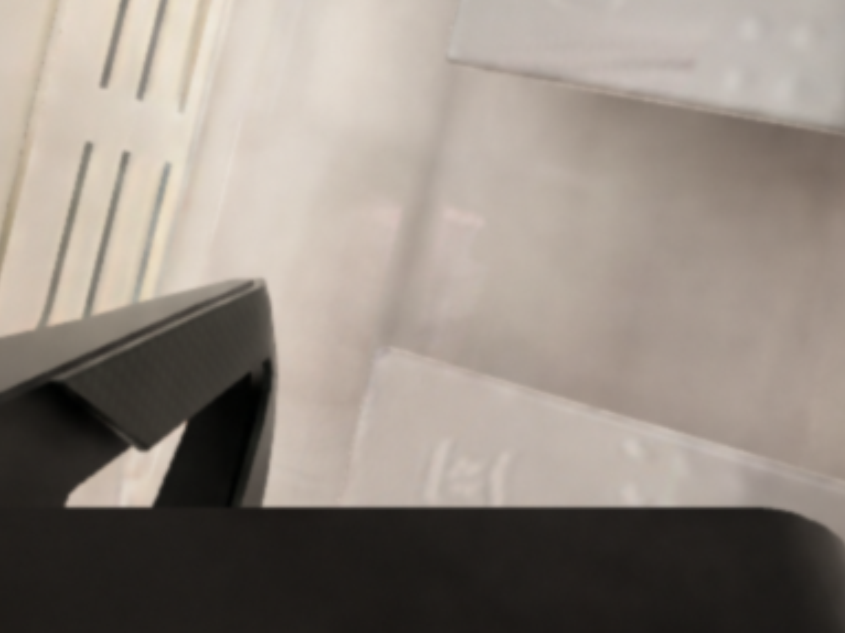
What two moves in the plane at right angles to the fingers would put the TCP in line with pixel x=296, y=376 in millimeters?

76 mm left and 103 mm down

teleop check: sideways distance from claw to pixel x=685, y=87 in millimeters?

23 mm right

Tell me the sideways offset of pixel x=535, y=142 relative to the end effector. Use millimeters.

6 mm left

In the gripper's frame of reference, is pixel x=685, y=87 up or down from the jaws' axis, and how much in millimeters?

4 mm up

How far ahead along the tool axis is pixel x=296, y=376 from the TCP in millimeters?

151 mm

